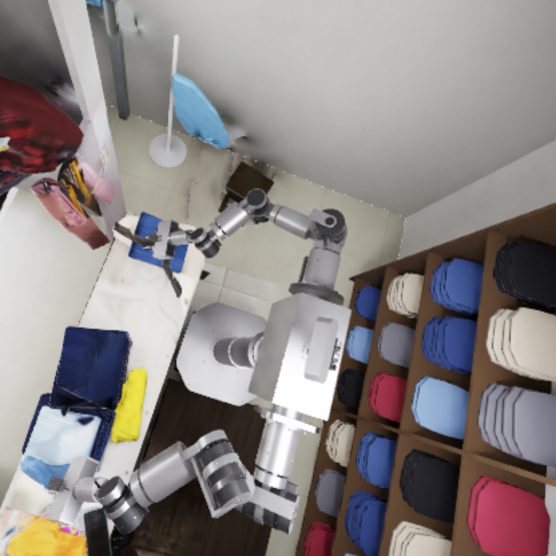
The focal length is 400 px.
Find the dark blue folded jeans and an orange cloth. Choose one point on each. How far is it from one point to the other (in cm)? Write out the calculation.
Dark blue folded jeans: at (102, 376), depth ≈ 131.9 cm
Orange cloth: at (36, 537), depth ≈ 137.7 cm
Difference in the image plane ≈ 63.1 cm
Depth difference = 137.7 − 131.9 = 5.8 cm
Distance = √(difference in the image plane² + depth difference²) = √(63.1² + 5.8²) = 63.4 cm
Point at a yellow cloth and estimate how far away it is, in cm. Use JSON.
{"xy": [128, 408], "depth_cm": 152.9}
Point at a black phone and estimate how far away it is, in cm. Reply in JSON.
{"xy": [95, 520], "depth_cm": 142.7}
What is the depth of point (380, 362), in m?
2.50
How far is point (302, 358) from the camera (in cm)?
110.5
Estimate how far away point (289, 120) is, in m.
2.70
